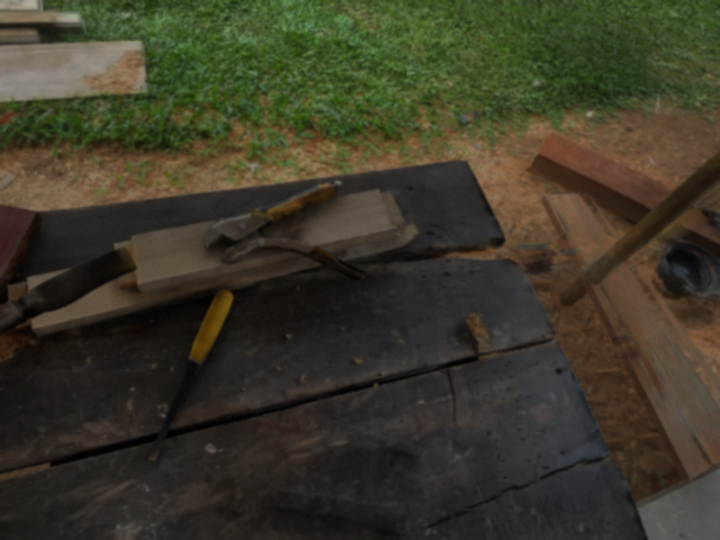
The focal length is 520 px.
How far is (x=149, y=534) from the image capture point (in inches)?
23.23

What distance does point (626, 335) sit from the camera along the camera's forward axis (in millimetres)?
1599

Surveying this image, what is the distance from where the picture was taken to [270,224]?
0.751 m

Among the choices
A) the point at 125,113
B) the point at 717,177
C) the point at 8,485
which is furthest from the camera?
the point at 125,113

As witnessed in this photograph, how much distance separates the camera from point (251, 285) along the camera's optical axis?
0.755 metres

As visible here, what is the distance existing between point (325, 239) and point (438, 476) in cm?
36.2

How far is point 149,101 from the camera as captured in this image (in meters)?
1.882

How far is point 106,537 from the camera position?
1.910 ft

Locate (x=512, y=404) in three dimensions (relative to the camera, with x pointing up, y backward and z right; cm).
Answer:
(-19.3, -74.0, 21.8)

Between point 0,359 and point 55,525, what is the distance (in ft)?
0.713

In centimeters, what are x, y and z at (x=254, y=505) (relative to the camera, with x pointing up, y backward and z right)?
(-28.4, -62.3, -12.7)

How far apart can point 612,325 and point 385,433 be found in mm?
1188

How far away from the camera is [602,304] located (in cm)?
164.0

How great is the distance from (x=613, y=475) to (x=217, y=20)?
2.162 m

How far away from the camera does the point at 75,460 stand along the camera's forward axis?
61.5 centimetres

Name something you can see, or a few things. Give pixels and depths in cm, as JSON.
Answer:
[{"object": "wood handled chisel", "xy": [55, 295], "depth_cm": 57.9}]

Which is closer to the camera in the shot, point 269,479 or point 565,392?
point 269,479

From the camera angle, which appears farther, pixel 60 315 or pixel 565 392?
pixel 565 392
